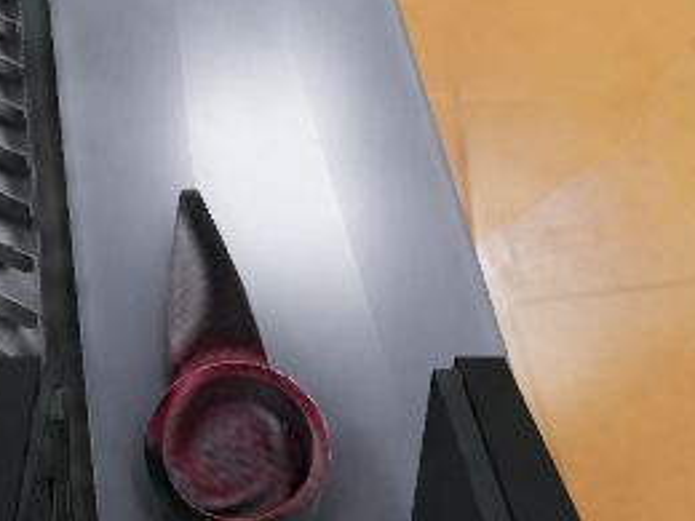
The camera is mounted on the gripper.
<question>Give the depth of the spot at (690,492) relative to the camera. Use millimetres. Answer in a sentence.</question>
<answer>In camera coordinates, the spot at (690,492) has a depth of 1059mm.</answer>
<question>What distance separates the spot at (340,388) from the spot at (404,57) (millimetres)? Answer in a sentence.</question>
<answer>From the spot at (340,388) to the spot at (404,57) it is 76mm.</answer>
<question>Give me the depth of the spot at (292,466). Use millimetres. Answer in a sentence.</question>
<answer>The spot at (292,466) is at a depth of 188mm.</answer>
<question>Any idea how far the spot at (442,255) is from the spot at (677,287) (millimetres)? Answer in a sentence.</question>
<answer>From the spot at (442,255) to the spot at (677,287) it is 991mm.</answer>
